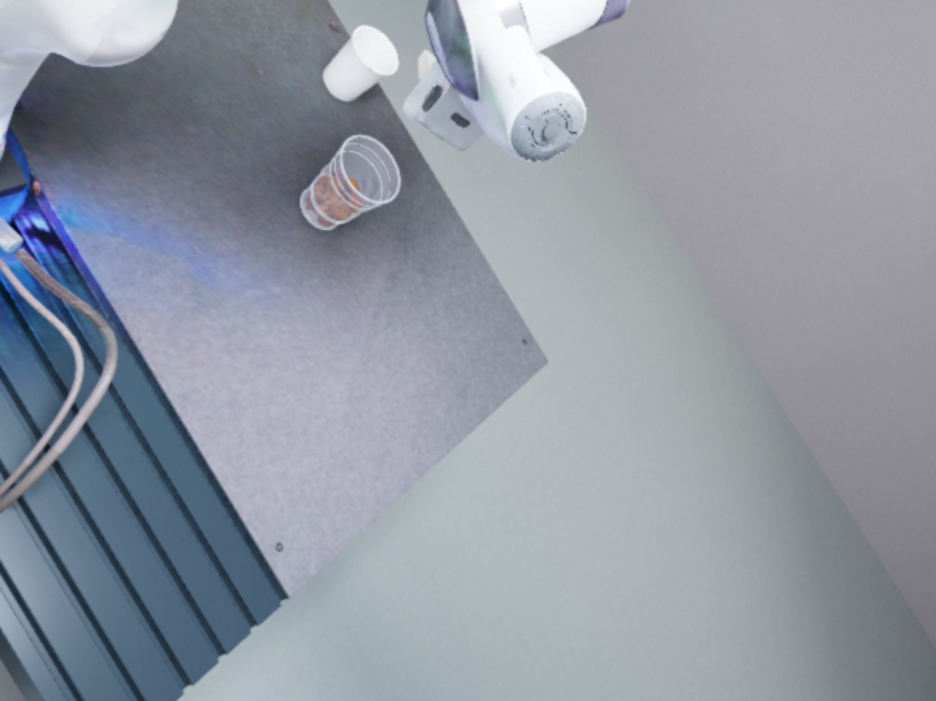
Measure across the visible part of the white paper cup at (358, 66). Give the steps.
True size ≈ 11.4 cm
Edge pixels: (332, 93), (386, 39)
Size in pixels = √((386 - 332)² + (93 - 39)²) = 76 px
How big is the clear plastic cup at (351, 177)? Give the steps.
True size ≈ 13.9 cm
Edge pixels: (300, 202), (393, 158)
Size in pixels = √((393 - 300)² + (202 - 158)²) = 103 px
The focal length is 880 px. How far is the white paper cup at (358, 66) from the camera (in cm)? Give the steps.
Distance from the camera = focal length × true size / size in pixels = 880 × 11.4 / 76 = 132.0 cm
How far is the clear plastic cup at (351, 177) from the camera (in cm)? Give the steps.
Distance from the camera = focal length × true size / size in pixels = 880 × 13.9 / 103 = 118.8 cm
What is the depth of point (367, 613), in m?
1.91
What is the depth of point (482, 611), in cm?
210.7
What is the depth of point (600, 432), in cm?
266.0
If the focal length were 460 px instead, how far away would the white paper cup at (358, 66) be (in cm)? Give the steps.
Distance from the camera = focal length × true size / size in pixels = 460 × 11.4 / 76 = 69.0 cm
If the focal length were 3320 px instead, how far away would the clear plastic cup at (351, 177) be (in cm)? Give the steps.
Distance from the camera = focal length × true size / size in pixels = 3320 × 13.9 / 103 = 448.0 cm
